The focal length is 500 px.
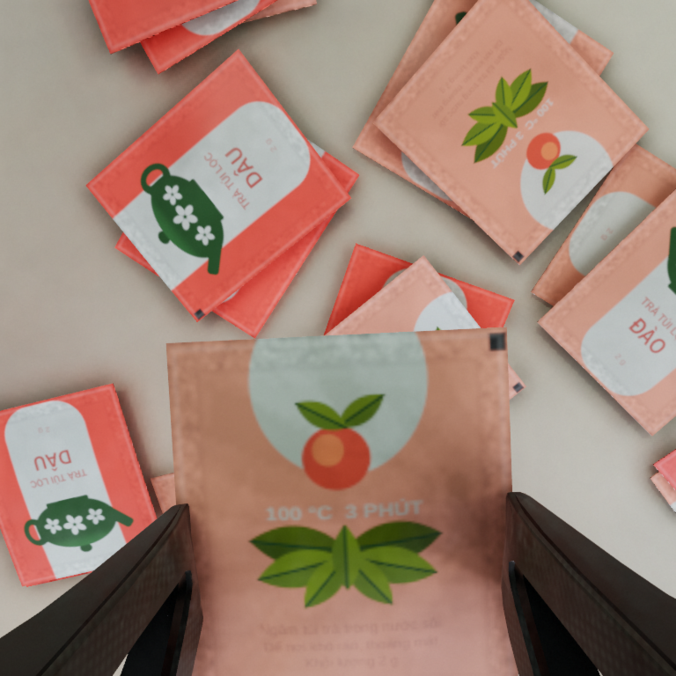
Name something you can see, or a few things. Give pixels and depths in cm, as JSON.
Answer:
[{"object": "pink tea packet", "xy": [479, 91], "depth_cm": 17.4}, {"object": "red tea packet", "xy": [214, 203], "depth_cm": 18.2}]

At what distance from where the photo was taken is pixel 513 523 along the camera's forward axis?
0.089 metres

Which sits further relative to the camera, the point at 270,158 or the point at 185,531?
the point at 270,158

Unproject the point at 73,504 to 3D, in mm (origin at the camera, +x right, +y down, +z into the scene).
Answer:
(-107, 68, 202)

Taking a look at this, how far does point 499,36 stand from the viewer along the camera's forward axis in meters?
0.172

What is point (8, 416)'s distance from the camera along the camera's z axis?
0.200 metres

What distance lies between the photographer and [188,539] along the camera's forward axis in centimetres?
9.3

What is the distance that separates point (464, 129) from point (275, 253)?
0.081 m

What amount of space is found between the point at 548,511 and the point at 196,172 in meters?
0.157

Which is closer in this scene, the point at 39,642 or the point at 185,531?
the point at 39,642

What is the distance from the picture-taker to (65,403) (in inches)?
7.81

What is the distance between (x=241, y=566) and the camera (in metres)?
0.096

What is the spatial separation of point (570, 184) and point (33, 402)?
0.730 ft

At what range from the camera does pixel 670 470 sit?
19.8 cm

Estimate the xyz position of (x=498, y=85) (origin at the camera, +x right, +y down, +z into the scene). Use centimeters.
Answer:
(5.6, -8.8, 17.4)

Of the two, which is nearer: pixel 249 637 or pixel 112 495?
pixel 249 637

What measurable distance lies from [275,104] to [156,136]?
4.5 cm

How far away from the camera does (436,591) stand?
95 millimetres
